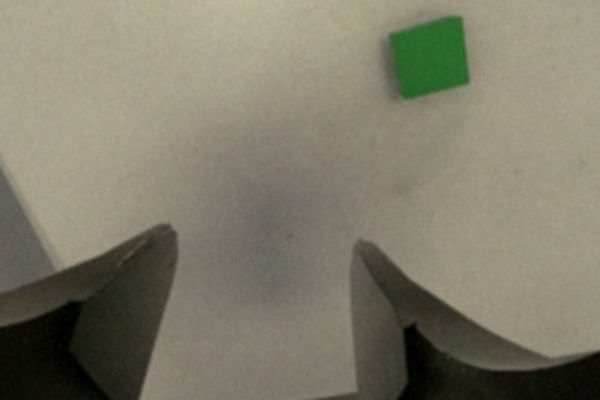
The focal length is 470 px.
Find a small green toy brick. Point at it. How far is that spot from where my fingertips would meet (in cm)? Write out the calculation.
Where the fingertips would meet: at (258, 231), depth ~ 14.1 cm
Small green toy brick: at (437, 63), depth ~ 22.7 cm
Forward = object depth - fingertip depth = 22.7 - 14.1 = 8.6 cm
Right of the fingertips ~ 8.3 cm
Down from the fingertips ~ -7.8 cm
Straight-line distance = sqrt(forward**2 + right**2 + down**2) = sqrt(8.6**2 + 8.3**2 + (-7.8)**2) = 14.3 cm
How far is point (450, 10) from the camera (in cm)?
23.9
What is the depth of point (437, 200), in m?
0.280
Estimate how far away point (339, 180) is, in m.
0.280
